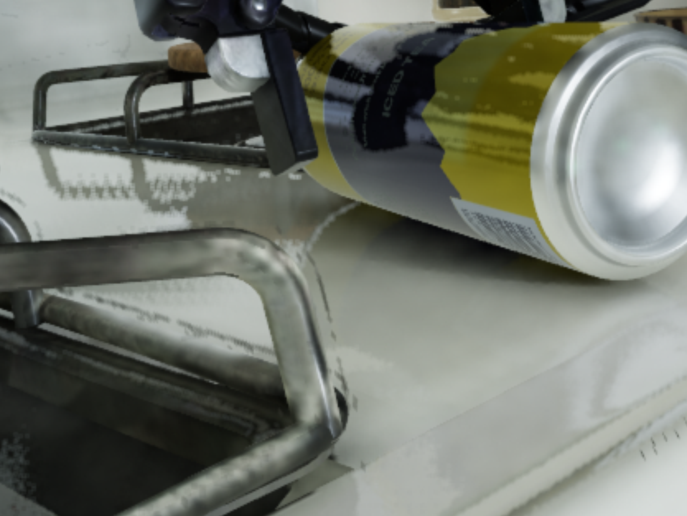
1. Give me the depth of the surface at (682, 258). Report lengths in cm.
26.4 centimeters.
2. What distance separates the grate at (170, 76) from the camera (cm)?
52.5 centimeters.
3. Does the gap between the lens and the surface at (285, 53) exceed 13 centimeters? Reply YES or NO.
YES.
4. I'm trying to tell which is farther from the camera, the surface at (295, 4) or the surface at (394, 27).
The surface at (295, 4).
